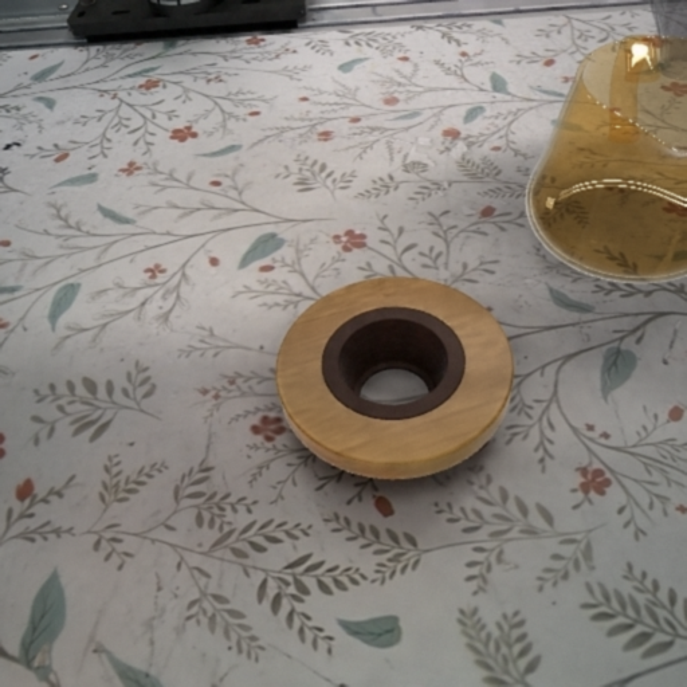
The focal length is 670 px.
camera-to-wooden ring @ (383, 329) distance (cm)	30
which farther the spot at pixel (263, 356) or the spot at pixel (6, 646)	spot at pixel (263, 356)
lens-to-spot at pixel (384, 580) distance (cm)	25
depth at the spot at pixel (2, 468) (cm)	30
true distance the wooden ring @ (383, 329) to the spot at pixel (361, 498) (cm)	8
the spot at pixel (611, 633) distance to camera (cm)	23
